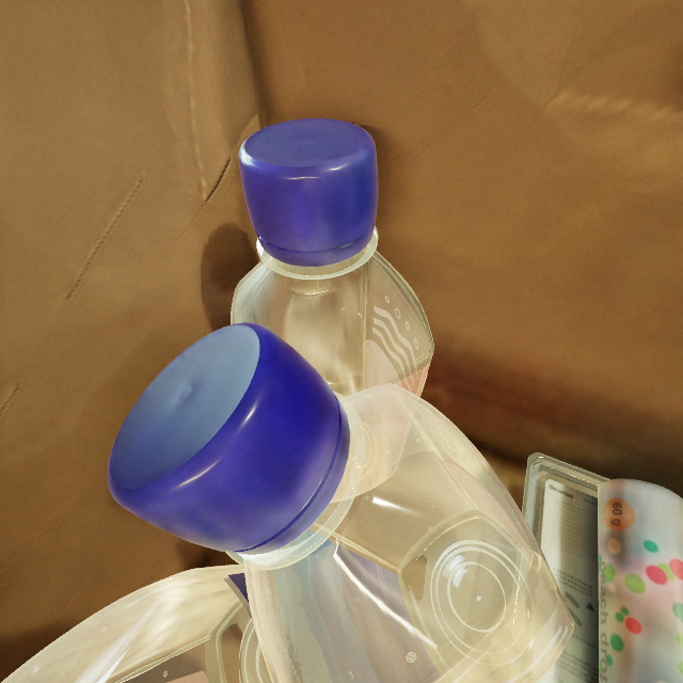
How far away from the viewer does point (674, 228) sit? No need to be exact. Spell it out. Nine centimetres.
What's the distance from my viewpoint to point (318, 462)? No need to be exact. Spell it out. Four centimetres.
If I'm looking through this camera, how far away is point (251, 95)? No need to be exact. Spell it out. Nine centimetres.
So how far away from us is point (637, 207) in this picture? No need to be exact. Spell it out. Nine centimetres.
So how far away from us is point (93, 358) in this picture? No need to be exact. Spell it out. Seven centimetres.
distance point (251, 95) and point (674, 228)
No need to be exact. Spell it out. Twelve centimetres.
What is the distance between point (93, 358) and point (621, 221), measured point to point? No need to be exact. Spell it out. Fourteen centimetres.
